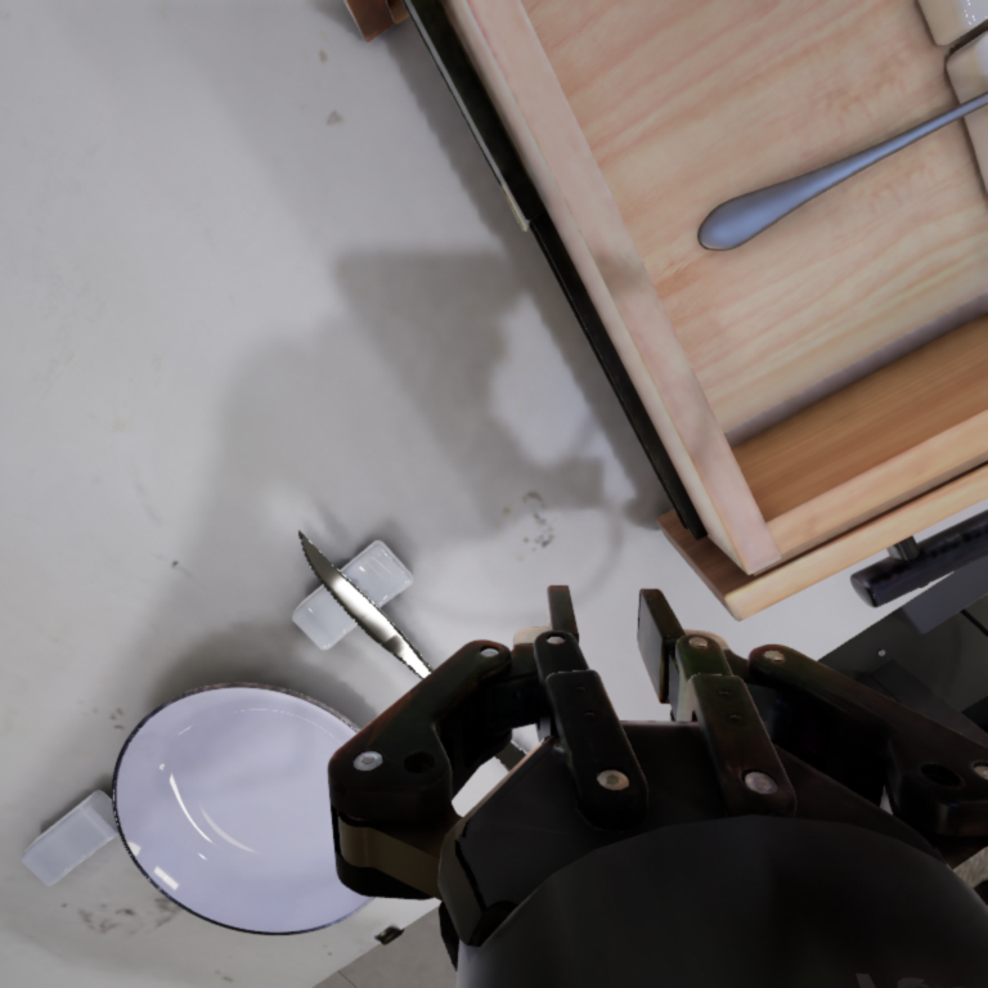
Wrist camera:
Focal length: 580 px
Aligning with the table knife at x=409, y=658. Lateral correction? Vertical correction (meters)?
Left 0.094 metres, down 0.091 metres.
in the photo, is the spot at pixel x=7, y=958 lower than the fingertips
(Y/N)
Y.
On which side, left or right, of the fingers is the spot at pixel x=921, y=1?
Right.
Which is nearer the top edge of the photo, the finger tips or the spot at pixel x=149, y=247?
The spot at pixel x=149, y=247.
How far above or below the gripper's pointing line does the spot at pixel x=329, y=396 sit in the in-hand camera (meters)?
Up 0.064 metres.
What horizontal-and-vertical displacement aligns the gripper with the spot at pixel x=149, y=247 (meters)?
Left 0.230 metres, up 0.143 metres.
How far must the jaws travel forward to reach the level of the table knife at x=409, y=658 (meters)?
0.126 metres.
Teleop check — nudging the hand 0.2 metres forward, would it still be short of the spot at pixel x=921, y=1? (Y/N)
N.
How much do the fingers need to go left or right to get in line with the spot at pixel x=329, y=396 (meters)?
Left 0.137 metres.
